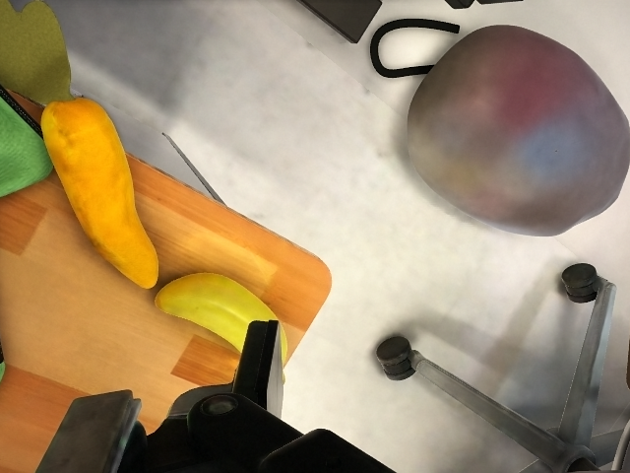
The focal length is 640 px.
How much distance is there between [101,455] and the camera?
0.095 metres

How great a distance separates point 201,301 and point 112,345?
66 mm

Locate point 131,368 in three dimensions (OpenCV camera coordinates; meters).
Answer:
(-0.110, 0.079, 0.389)

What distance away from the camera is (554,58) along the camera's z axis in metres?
0.935

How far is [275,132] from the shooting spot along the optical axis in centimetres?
97.1

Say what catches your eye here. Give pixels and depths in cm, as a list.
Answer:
- yellow banana (218, 306): 36.2 cm
- office chair (551, 446): 106.7 cm
- orange yellow vegetable (94, 178): 32.2 cm
- rounded grey bag (515, 132): 91.6 cm

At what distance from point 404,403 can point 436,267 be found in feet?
0.874

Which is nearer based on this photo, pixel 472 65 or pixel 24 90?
pixel 24 90

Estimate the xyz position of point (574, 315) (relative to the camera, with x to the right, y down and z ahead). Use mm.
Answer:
(513, 157, 1265)

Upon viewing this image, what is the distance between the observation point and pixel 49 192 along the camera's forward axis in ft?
1.140

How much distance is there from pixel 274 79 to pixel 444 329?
0.547 metres

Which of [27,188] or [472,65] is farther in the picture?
[472,65]

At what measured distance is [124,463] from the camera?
10.0 centimetres

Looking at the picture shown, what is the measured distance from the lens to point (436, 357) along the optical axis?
3.888 ft

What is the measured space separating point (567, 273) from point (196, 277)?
39.22 inches

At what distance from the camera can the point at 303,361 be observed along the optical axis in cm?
109.8

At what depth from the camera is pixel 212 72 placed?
0.918 meters
